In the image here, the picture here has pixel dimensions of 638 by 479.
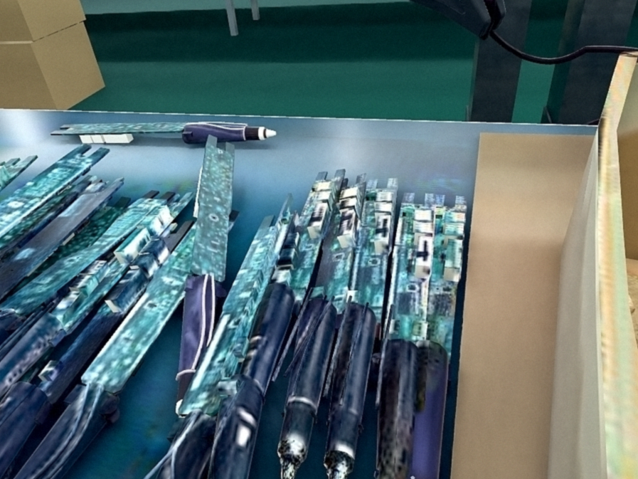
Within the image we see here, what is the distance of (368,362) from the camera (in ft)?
0.458

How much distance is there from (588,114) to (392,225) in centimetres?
46.0

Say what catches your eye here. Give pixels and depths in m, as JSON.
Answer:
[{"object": "circuit board", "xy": [230, 475], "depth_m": 0.112}]

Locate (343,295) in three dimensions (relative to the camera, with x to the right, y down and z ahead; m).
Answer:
(0.008, 0.019, 0.167)

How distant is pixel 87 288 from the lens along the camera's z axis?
0.590 ft

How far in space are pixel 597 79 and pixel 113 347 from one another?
21.99 inches

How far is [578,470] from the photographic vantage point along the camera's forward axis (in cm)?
6.8

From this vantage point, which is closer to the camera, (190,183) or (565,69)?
(190,183)

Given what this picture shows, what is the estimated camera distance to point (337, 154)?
0.879ft

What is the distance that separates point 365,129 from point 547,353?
7.07 inches

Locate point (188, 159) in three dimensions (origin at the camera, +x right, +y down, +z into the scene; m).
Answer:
(-0.075, -0.046, 0.278)

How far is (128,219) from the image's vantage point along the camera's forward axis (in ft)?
0.707

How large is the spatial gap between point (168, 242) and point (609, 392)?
17.7 cm

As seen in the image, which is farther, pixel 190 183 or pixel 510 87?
pixel 510 87

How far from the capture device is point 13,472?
131 mm

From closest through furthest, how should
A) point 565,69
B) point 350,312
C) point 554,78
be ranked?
point 350,312 → point 565,69 → point 554,78

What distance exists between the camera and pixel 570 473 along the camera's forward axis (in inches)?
3.01

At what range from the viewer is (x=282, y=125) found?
30.5cm
